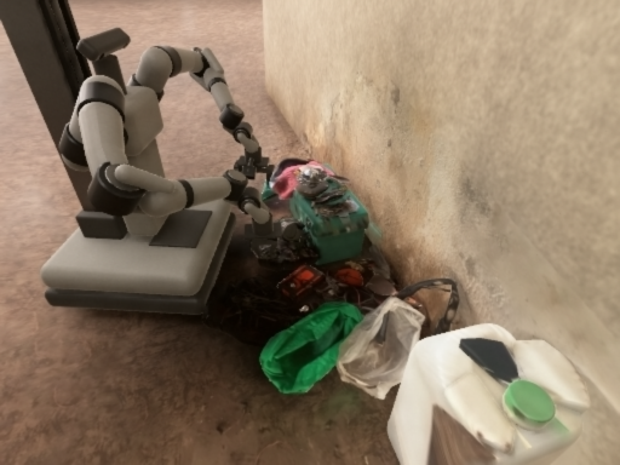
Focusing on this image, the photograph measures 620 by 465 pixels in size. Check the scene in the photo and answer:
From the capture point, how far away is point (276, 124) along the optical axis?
2.468 meters

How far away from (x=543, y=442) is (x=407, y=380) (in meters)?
0.235

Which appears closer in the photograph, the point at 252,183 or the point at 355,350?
the point at 355,350

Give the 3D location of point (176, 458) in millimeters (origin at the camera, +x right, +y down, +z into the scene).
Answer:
(-311, 524, 836)

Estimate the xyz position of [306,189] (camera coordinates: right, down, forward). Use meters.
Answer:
(-0.012, -0.163, 1.368)

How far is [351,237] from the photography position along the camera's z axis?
1.335m

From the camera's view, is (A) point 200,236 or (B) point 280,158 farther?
(B) point 280,158

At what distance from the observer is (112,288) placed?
104.8 cm

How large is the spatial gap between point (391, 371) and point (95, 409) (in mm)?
762

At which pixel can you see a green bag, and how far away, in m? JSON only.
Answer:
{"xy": [314, 345], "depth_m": 1.001}

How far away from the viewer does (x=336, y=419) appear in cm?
91.3

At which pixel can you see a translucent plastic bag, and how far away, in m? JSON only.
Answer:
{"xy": [379, 371], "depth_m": 0.911}

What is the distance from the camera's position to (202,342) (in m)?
1.085

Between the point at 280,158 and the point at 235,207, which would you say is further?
the point at 280,158

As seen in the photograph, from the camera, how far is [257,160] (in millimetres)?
1209

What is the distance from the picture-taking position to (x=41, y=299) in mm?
1201

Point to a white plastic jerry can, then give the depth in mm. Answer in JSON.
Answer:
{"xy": [437, 401], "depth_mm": 625}

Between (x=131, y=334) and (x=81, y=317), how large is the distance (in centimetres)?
19.1

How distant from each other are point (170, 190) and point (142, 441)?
61.7 centimetres

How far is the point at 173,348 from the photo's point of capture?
1.066 m
